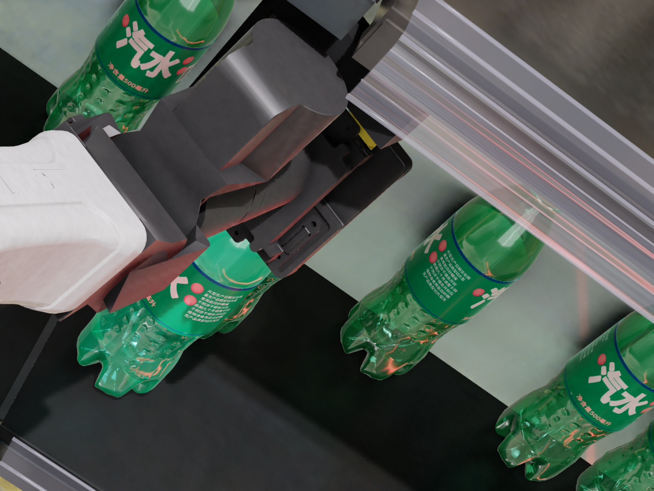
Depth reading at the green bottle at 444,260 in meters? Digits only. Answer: 1.23
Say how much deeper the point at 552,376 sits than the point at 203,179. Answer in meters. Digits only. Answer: 0.52
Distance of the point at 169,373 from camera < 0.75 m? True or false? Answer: false
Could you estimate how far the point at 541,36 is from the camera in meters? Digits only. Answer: 0.89
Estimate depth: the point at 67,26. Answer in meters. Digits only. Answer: 1.27
